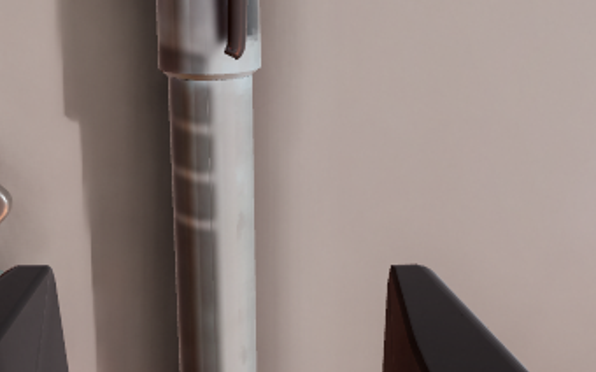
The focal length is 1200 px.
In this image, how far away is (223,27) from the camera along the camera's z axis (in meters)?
0.125

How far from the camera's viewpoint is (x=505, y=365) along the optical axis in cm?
6.8

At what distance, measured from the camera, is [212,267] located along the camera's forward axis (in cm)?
13.1

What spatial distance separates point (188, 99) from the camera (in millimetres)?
128

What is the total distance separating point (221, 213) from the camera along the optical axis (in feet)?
0.427

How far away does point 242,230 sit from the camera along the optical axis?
132mm

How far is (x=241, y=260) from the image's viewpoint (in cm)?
13.3

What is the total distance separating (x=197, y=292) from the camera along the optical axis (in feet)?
0.435

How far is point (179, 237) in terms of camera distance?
13.3 centimetres
